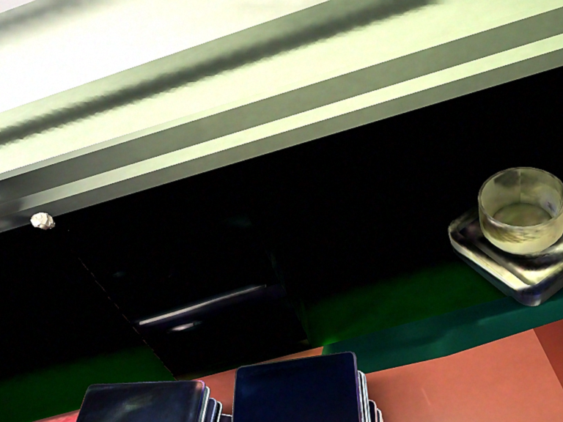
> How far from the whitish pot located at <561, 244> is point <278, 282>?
16.0 inches
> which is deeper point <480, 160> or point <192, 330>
point <480, 160>
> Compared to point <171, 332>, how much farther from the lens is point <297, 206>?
10.7 inches
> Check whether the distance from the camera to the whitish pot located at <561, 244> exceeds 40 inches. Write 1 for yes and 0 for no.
0
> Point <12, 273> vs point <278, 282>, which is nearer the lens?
point <278, 282>
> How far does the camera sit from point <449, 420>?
28.1 inches
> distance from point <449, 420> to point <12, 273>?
35.3 inches
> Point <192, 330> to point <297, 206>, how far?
13.9 inches
